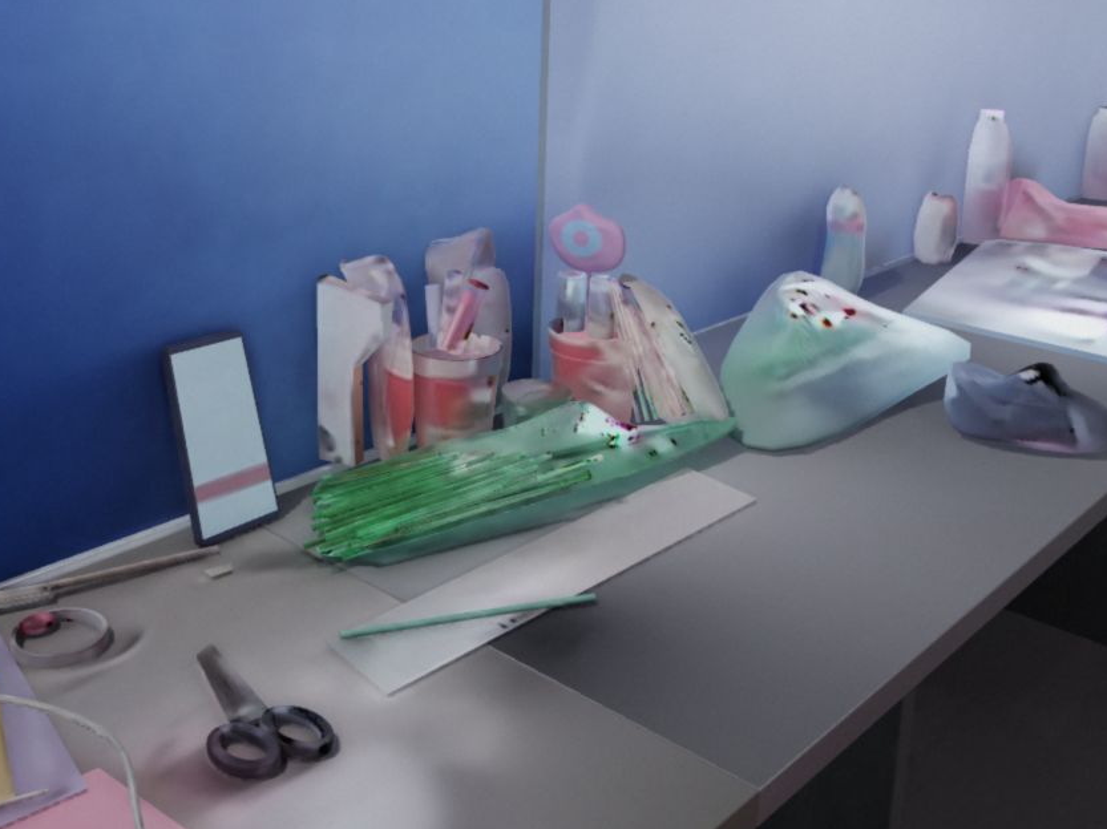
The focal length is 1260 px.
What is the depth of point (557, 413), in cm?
112.8
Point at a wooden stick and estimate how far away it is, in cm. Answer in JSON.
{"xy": [27, 593], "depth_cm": 89.1}
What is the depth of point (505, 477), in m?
1.008
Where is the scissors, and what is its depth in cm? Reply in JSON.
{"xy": [239, 700], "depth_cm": 77.9}
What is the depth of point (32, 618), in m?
0.857
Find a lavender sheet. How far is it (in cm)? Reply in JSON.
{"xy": [5, 671], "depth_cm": 81.3}
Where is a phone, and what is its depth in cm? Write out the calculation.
Location: (223, 456)
Endpoints: (197, 338), (238, 532)
Size in pixels = sqrt((238 - 197)^2 + (532 - 338)^2) = 198 px
True size: about 16.0 cm
Depth = focal length * true size / size in pixels = 1260 * 16.0 / 198 = 101.8 cm
